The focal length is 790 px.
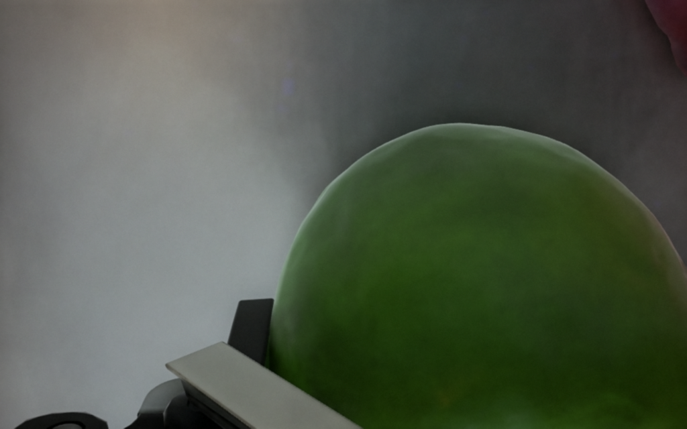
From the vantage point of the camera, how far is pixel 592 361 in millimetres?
109

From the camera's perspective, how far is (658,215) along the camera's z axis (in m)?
0.190

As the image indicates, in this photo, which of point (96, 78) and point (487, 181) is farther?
point (96, 78)

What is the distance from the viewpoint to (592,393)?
0.359ft

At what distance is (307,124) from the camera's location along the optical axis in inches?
7.03

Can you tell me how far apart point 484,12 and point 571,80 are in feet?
0.084

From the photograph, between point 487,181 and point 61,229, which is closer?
point 487,181

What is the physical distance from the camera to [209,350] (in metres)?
0.111

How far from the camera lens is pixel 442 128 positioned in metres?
0.144

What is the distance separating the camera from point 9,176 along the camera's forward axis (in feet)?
0.589

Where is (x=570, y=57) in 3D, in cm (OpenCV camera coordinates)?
(5.1, -3.5, 17.6)

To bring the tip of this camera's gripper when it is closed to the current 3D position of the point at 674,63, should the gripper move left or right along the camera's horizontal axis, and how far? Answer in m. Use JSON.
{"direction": "right", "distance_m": 0.048}

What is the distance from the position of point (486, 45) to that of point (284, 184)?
0.182 ft

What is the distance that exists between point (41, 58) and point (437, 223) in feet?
0.336

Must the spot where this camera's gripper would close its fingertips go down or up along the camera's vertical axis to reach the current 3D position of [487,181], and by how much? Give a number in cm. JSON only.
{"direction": "up", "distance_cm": 2.7}

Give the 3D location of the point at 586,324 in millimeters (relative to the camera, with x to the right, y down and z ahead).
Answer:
(34, 15, 110)

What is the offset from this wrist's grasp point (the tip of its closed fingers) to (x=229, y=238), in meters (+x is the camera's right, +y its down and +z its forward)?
(-0.054, -0.016, 0.016)

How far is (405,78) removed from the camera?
17.6cm

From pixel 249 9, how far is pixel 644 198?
10.3cm

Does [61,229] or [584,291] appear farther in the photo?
[61,229]

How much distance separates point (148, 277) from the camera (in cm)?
18.9

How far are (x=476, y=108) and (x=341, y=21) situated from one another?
3.6 centimetres

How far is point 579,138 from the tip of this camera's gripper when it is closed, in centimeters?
5.0

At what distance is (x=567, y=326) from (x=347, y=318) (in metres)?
0.031

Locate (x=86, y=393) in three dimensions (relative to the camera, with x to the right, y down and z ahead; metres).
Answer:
(-0.065, 0.045, 0.199)
